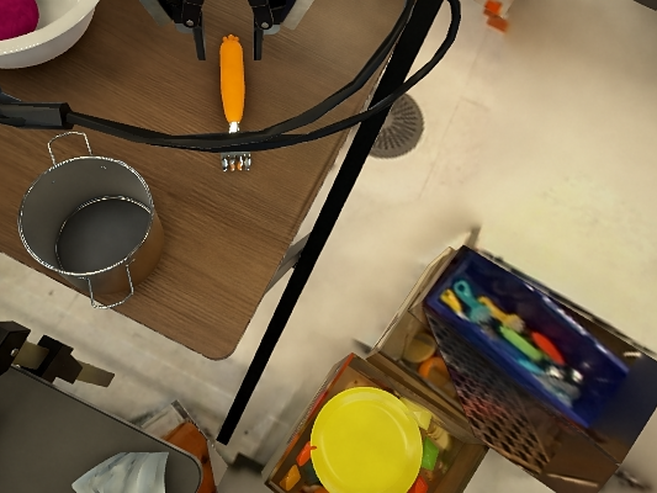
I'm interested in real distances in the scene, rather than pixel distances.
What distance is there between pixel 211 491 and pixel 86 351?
14.73 inches

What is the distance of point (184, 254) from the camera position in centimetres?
42.7

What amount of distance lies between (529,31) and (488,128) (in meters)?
0.36

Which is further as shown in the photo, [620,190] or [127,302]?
[620,190]

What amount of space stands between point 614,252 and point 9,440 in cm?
131.6

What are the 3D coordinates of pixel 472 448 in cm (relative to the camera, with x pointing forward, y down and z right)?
(92.2, 35.6, 25.4)

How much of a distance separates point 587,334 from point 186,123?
0.82m

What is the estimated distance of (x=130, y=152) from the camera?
45.0cm

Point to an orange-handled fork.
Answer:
(229, 70)

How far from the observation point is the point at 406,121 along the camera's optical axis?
1.32 meters

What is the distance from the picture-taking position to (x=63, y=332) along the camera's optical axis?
1035 millimetres

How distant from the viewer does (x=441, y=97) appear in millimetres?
1360

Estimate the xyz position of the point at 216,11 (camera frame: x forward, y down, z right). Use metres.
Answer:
(0.513, -0.236, -0.113)

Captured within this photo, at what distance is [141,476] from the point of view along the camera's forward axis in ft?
1.03

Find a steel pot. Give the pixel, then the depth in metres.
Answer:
(115,250), 0.419 metres

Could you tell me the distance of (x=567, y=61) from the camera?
4.794 ft

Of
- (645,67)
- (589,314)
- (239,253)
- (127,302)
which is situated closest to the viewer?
(127,302)

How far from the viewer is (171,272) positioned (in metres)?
0.42

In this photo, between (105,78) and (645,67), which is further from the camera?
(645,67)
